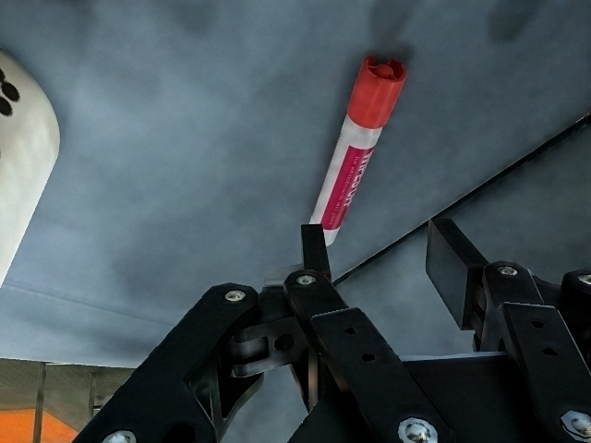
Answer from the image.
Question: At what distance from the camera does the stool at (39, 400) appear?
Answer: About 1463 mm.

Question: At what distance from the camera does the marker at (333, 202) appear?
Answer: About 245 mm.

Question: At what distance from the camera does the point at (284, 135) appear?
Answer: About 225 mm.

